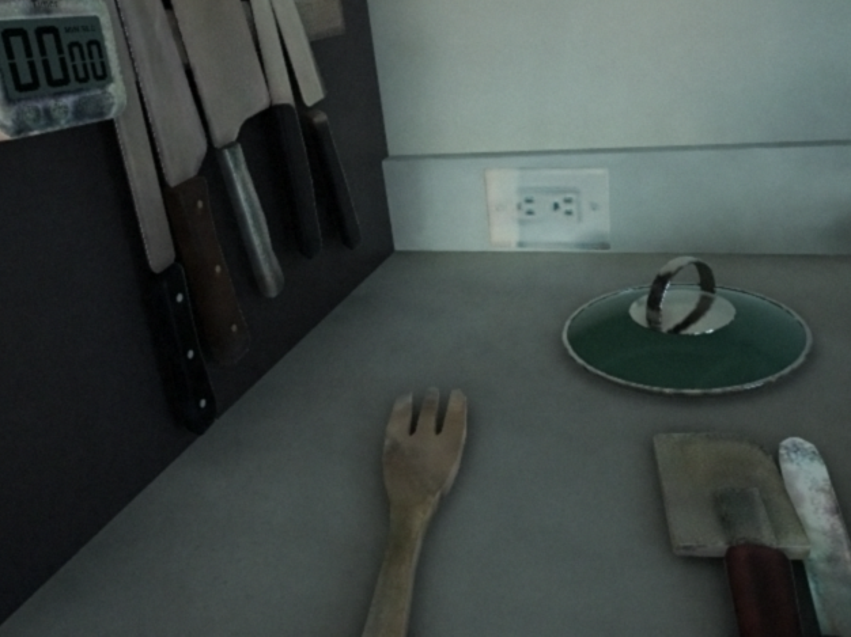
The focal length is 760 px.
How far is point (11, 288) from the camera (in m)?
0.383
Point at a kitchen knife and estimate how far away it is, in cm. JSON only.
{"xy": [278, 90], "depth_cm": 57.7}
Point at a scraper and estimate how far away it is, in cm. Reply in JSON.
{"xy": [698, 471], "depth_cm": 41.6}
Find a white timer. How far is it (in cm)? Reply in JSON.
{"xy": [15, 78], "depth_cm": 33.8}
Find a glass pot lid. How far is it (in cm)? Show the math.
Position in the image: (640, 333)
Edge pixels: (564, 327), (808, 327)
Span in pixels = 808 - 564 = 244 px
Actual span ≈ 17.6 cm
Depth = focal length × actual span / span in pixels = 760 × 17.6 / 244 = 54.8 cm
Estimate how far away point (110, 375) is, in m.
0.446
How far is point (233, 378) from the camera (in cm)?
55.7
